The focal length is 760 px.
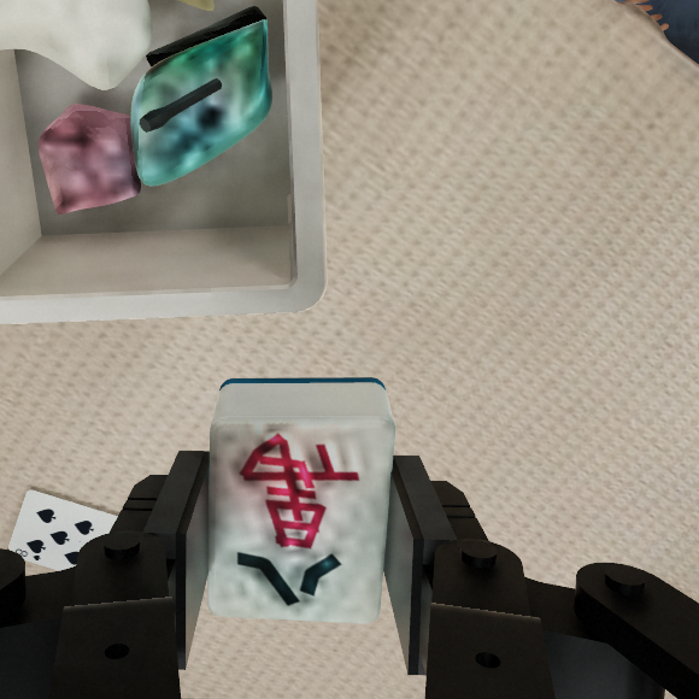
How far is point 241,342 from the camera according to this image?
0.461m

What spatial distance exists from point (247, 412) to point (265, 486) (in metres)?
0.014

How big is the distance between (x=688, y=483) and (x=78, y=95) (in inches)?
18.21

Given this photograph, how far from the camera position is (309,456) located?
5.57 inches

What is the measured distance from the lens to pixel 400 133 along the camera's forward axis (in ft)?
1.359

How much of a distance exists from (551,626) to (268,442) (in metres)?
0.056

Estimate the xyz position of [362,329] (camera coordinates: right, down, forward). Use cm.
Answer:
(0.7, -1.3, 46.3)

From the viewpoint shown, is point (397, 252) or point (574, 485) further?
point (574, 485)

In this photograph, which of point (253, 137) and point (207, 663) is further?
point (207, 663)

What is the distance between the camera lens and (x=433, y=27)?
39.1 cm

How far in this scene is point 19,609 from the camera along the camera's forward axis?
10.3cm

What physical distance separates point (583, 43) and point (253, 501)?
1.154 feet

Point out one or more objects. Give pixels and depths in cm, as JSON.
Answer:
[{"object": "mahjong tile", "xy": [272, 445], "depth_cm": 14.0}]

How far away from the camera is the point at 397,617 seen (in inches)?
5.37

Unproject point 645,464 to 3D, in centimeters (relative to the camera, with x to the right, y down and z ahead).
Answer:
(18.9, 7.1, 52.0)

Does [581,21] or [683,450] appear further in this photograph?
[683,450]

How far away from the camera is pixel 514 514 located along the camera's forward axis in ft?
1.732

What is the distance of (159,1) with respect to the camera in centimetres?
20.7
